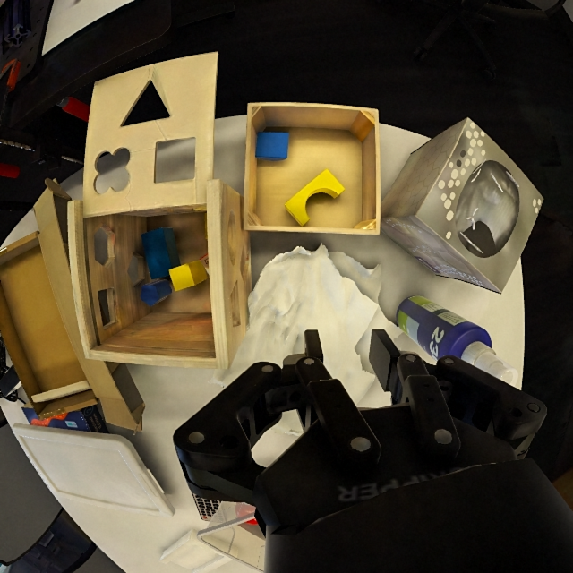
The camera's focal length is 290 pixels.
[INFO] the white lid at (x=127, y=479) depth value: 35.4 cm
[INFO] the wooden shape sorter box at (x=209, y=308) camera depth: 34.1 cm
[INFO] Euclidean distance pixel (x=34, y=137) to the blue spray bottle at (x=444, y=337): 47.5 cm
[INFO] measured depth of the grey tissue box at (x=450, y=203): 19.5 cm
